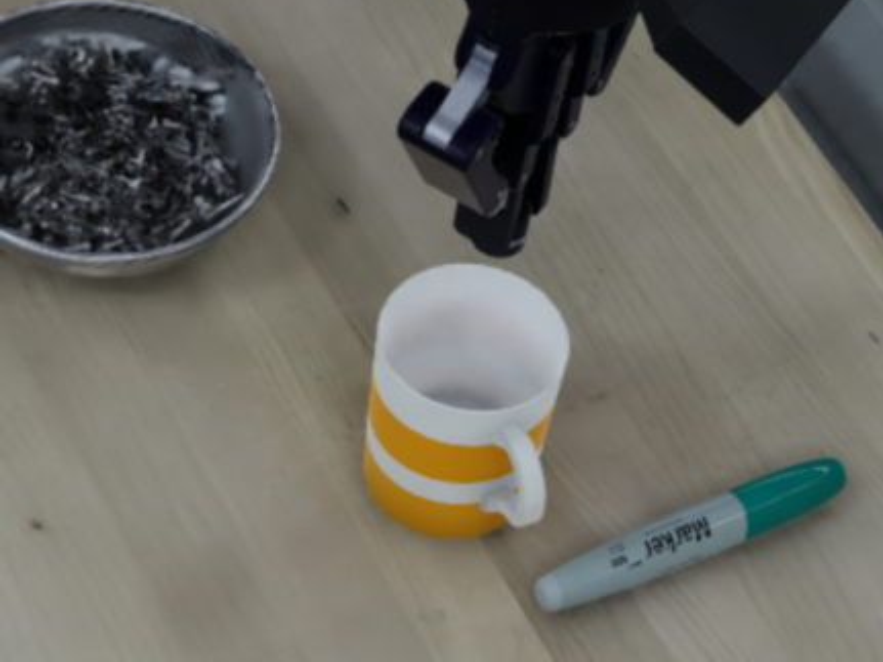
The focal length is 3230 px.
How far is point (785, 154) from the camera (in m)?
1.40
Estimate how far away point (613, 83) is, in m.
1.41
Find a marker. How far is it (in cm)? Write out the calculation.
Position in the image: (611, 568)
Opposite edges: (536, 598), (745, 512)
Span in the image = √((745 − 536)² + (598 − 512)²) = 226 px
Physical span ≈ 9.0 cm
Distance = focal length × physical span / span in the image = 3230 × 9.0 / 226 = 128.6 cm
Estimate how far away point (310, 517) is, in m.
1.23
